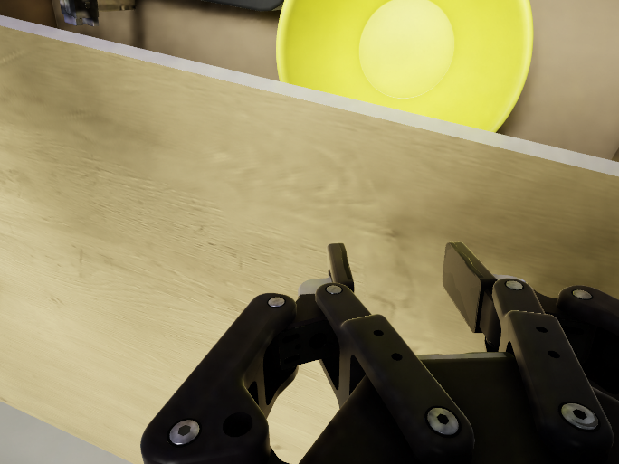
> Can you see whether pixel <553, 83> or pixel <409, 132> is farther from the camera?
Pixel <553, 83>.
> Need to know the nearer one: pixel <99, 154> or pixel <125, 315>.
Pixel <99, 154>.
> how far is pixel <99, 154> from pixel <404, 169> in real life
About 9.3 inches.
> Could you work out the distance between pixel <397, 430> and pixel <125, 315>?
About 16.0 inches.
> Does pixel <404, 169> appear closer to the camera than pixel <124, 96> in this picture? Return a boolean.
True
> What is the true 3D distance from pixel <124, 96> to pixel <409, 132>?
About 7.8 inches.
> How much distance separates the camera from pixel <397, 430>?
About 3.0 inches.
